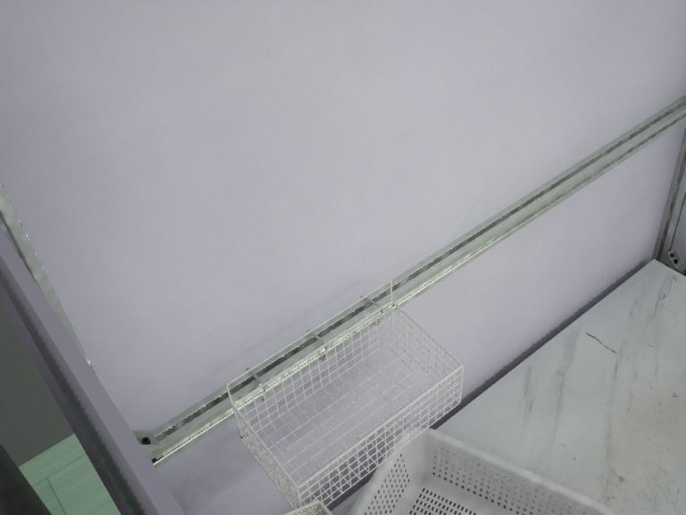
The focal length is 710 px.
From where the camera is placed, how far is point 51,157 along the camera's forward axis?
62.7 cm

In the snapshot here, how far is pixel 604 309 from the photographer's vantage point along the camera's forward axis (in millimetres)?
1475

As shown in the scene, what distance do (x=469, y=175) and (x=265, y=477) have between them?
1.781 ft

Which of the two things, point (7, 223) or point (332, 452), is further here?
point (332, 452)

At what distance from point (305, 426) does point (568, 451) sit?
48.1 cm

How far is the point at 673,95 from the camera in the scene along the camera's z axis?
1303 mm

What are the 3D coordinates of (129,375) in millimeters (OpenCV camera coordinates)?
(-242, 134, 809)

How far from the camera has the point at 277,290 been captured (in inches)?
35.19

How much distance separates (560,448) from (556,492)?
7.31 inches

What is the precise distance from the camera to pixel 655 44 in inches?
46.25

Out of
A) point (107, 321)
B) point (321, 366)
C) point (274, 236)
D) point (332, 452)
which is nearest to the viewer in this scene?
point (107, 321)

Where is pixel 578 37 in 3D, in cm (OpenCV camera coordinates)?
(33.9, -31.6, 103.1)

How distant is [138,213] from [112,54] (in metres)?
0.16

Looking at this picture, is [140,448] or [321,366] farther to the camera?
[321,366]

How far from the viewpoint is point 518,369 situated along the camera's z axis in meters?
1.38

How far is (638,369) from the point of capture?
135.5cm

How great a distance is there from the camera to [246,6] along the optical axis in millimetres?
674
